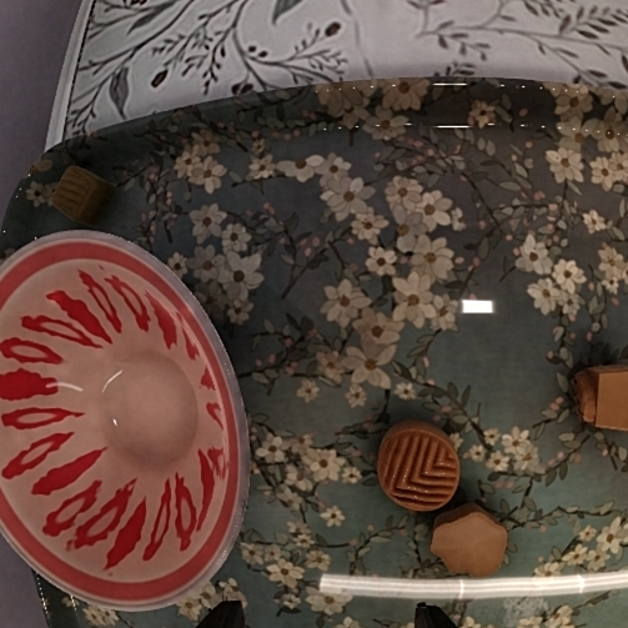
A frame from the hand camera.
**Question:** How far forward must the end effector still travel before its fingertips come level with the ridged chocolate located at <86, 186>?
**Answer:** 0.111 m

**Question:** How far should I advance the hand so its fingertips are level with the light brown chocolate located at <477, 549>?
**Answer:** 0.049 m

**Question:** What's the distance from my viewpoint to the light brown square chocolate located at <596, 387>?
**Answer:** 0.129 m

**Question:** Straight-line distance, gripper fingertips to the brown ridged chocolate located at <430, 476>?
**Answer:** 0.065 m

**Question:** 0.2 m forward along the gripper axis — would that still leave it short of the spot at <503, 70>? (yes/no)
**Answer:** No

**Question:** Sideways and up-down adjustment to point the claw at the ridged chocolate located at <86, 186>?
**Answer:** 0.105 m left / 0.098 m up

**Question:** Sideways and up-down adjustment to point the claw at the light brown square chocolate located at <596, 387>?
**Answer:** 0.088 m right / 0.033 m up

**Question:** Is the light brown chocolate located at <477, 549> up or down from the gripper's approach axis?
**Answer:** Down

